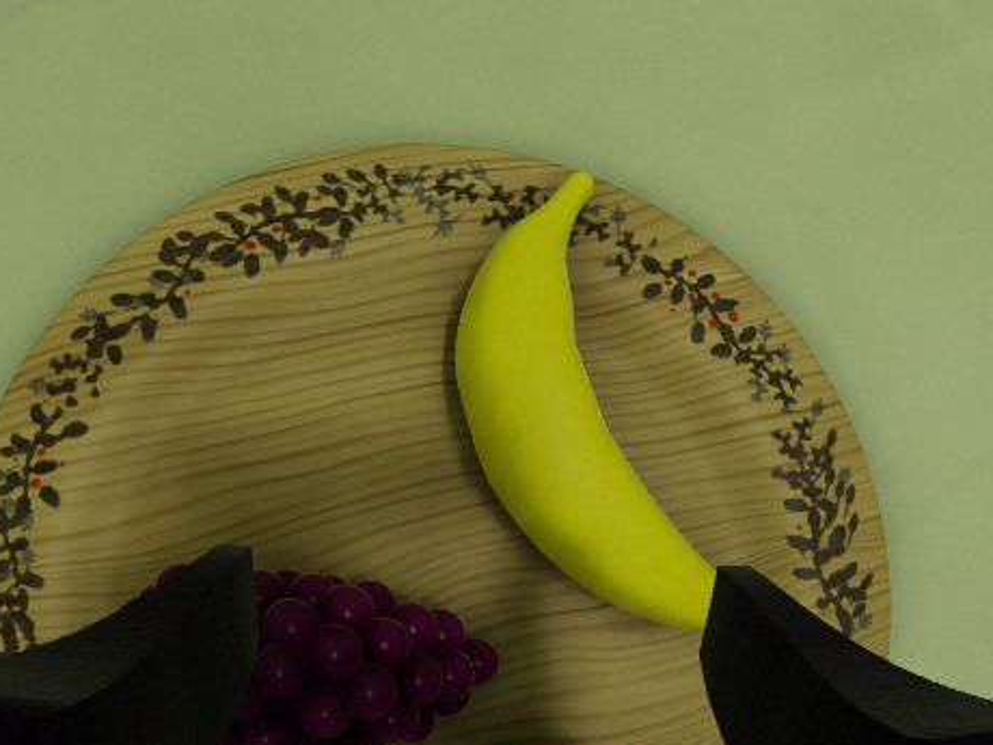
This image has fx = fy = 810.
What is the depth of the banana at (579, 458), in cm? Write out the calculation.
Actual size ≈ 11.5 cm
Endpoints: (507, 231), (627, 610)
Apparent size = √((627 - 507)² + (610 - 231)²) = 398 px
Depth = focal length · actual size / apparent size = 810 · 11.5 / 398 = 23.4 cm
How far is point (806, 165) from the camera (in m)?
0.29
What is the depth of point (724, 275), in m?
0.26
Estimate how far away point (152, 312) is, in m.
0.24
